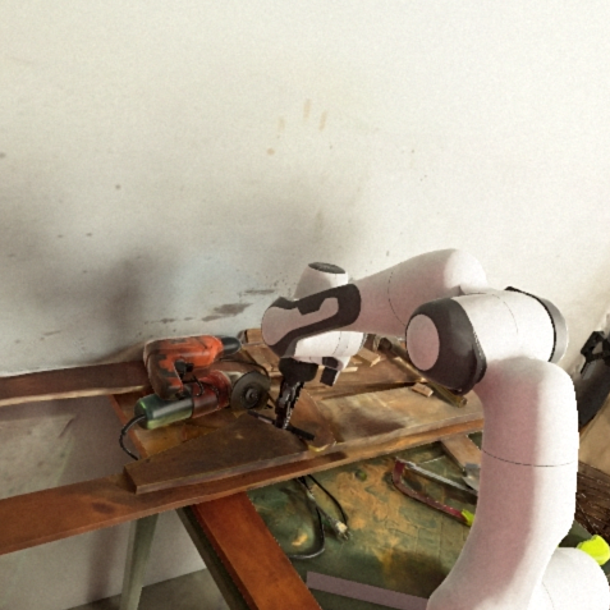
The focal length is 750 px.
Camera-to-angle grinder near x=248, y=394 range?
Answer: Around 1.58 m
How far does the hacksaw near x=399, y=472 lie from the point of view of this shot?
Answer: Around 1.61 m
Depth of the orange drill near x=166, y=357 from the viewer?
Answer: Around 1.57 m
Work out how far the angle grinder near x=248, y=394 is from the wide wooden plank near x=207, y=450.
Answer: Around 0.19 m
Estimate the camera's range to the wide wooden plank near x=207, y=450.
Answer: Around 1.42 m
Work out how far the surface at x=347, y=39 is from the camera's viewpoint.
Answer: Around 1.48 m
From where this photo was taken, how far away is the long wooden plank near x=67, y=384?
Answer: Around 1.47 m
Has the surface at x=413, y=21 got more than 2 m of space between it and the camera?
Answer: No
